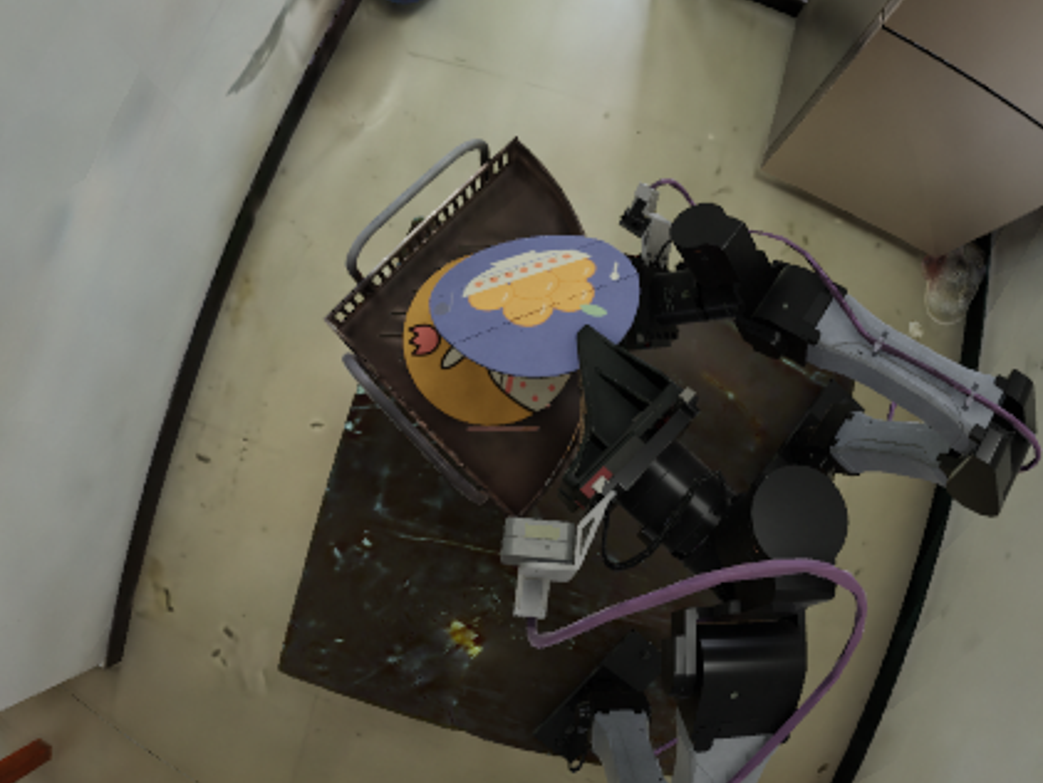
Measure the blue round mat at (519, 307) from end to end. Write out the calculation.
Physical size: about 15.6 cm
Opposite edges: (428, 307), (639, 307)
Apparent size = 639 - 428 = 211 px
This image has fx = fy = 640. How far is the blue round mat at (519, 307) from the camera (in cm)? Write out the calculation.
Depth = focal length * physical size / apparent size = 640 * 15.6 / 211 = 47.3 cm
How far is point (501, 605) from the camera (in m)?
0.84
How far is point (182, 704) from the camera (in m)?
1.47
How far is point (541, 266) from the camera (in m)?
0.50
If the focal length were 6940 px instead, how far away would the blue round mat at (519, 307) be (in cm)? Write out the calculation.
Depth = focal length * physical size / apparent size = 6940 * 15.6 / 211 = 513.1 cm
